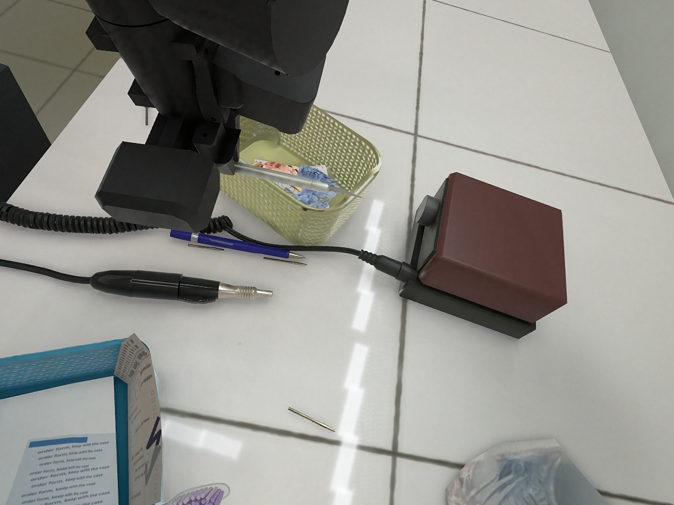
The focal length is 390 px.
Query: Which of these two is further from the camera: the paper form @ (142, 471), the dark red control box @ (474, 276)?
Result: dark red control box
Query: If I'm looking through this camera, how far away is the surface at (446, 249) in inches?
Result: 15.1
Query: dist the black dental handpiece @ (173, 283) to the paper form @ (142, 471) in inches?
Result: 6.4
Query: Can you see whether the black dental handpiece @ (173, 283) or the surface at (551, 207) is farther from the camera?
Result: surface at (551, 207)
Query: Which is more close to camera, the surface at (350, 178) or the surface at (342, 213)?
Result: surface at (342, 213)
